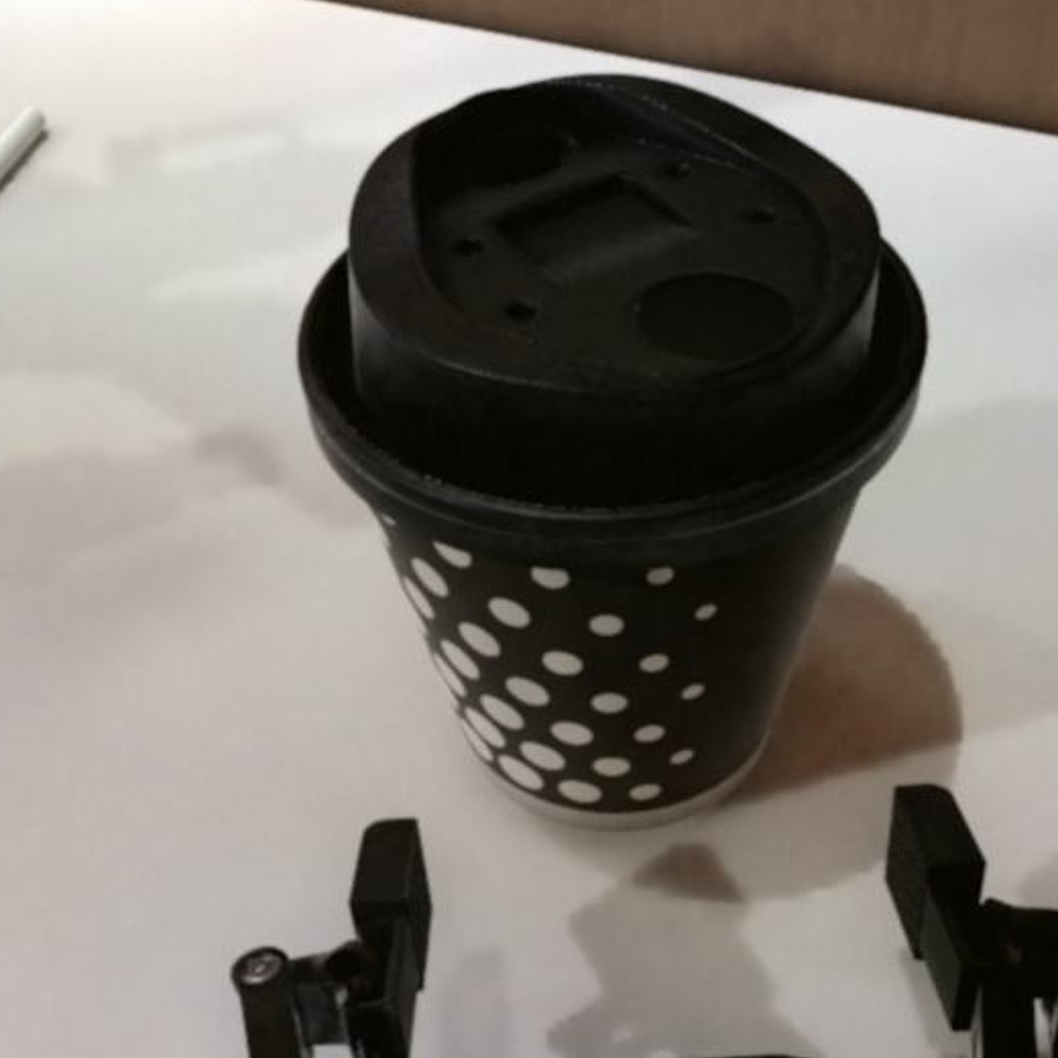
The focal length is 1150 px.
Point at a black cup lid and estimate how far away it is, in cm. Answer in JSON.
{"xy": [650, 180], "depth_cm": 16.4}
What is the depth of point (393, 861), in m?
0.16
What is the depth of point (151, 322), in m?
0.33
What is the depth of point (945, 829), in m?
0.16
